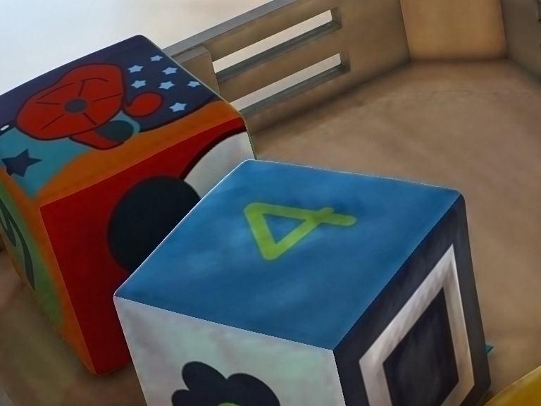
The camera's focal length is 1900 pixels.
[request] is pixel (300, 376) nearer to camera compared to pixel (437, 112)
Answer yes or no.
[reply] Yes.
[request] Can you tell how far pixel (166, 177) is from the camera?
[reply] 62.8 centimetres.
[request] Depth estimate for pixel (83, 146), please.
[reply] 63.2 centimetres.
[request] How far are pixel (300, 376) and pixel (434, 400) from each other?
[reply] 5.9 centimetres.
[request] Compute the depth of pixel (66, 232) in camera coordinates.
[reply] 61.8 centimetres.
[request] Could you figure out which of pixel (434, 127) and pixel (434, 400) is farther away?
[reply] Pixel (434, 127).
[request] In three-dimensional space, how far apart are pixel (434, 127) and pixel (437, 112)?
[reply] 1.1 centimetres.
